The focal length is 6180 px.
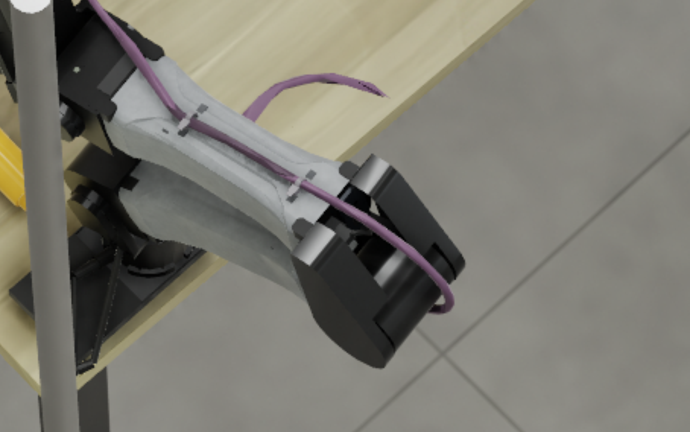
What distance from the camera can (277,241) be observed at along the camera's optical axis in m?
4.22

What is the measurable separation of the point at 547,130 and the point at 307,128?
2.702 ft

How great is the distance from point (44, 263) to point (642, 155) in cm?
162.7

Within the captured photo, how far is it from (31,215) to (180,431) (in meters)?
1.55

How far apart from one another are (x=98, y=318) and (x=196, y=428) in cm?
78.7

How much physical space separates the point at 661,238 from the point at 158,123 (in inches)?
45.83

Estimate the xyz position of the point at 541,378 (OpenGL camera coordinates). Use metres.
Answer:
(0.166, -0.137, -5.230)

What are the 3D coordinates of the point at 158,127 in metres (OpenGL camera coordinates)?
(-0.126, 0.060, -4.184)

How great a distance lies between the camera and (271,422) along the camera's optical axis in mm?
5212

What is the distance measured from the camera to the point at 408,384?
5.23m

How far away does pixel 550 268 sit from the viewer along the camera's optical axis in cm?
526.5

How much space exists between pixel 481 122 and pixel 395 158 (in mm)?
81

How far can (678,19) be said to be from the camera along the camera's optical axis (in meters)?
5.35

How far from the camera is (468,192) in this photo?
5.29 meters

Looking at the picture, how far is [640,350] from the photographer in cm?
524.1

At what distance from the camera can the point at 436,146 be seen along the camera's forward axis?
5302 millimetres

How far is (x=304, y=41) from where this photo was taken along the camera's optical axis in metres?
4.54

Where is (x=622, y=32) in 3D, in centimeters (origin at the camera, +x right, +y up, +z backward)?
(23.9, 15.8, -534.2)
